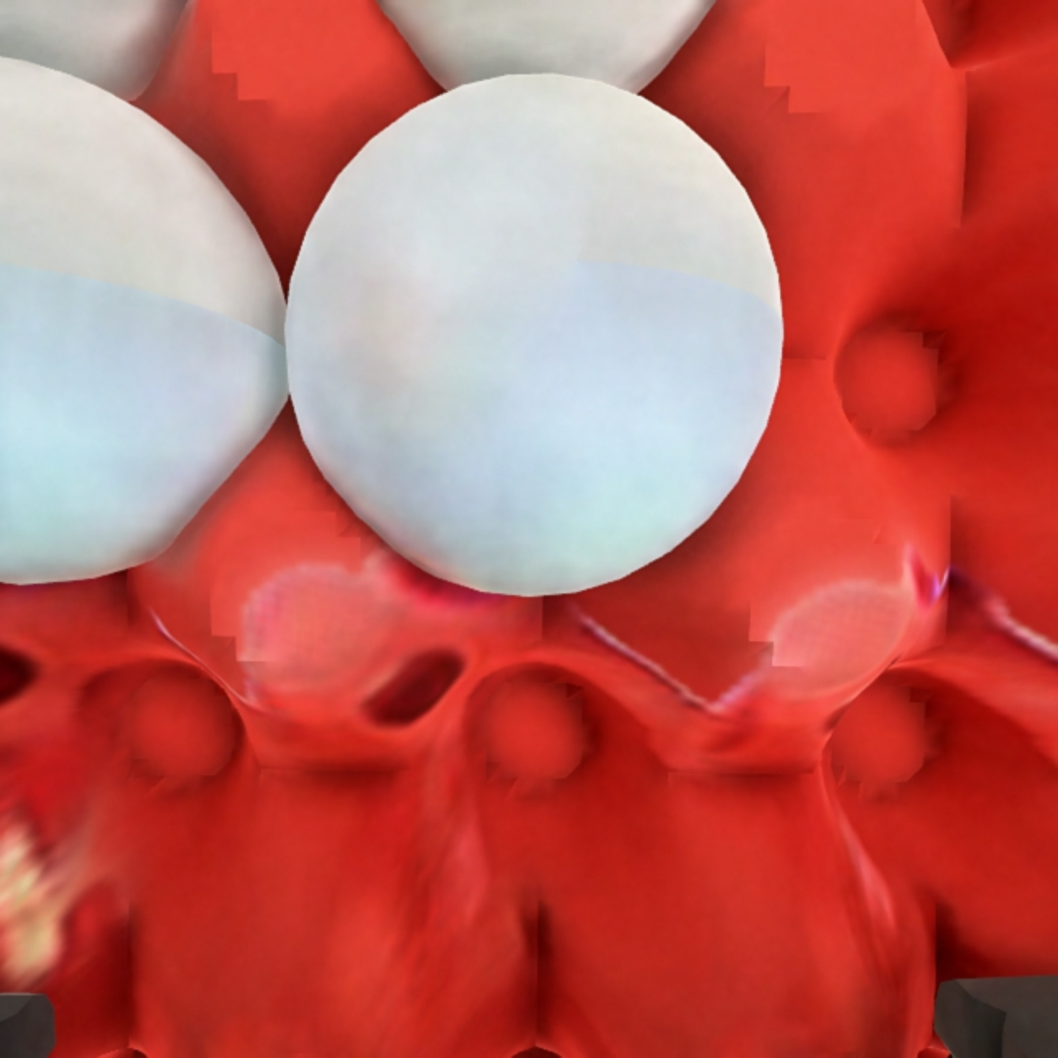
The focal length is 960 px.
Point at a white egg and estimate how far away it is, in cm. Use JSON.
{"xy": [548, 400], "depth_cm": 6.5}
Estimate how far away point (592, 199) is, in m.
0.06
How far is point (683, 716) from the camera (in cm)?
10.0
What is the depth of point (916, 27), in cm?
8.0
